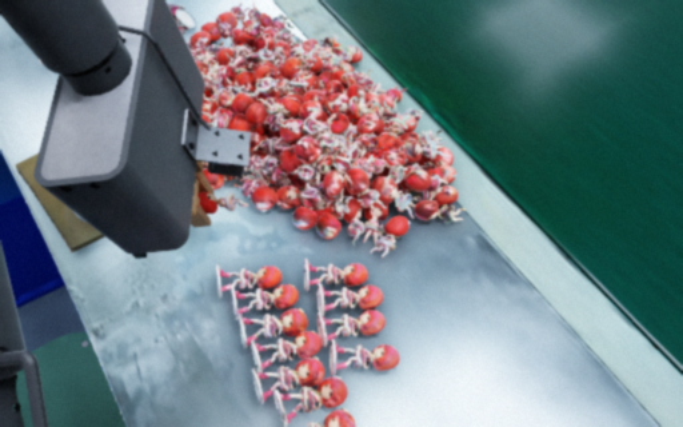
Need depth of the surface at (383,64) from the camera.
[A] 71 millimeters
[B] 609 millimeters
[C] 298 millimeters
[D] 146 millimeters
B

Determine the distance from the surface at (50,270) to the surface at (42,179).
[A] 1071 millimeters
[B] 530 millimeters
A

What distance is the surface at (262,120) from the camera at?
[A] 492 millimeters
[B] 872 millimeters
A

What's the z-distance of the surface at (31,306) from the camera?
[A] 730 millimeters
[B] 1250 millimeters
B

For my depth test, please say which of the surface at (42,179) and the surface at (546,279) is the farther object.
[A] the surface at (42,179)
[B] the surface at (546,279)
B

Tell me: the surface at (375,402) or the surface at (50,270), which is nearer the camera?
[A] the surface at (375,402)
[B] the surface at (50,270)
A

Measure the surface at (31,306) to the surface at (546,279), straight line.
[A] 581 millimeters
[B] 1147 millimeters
B

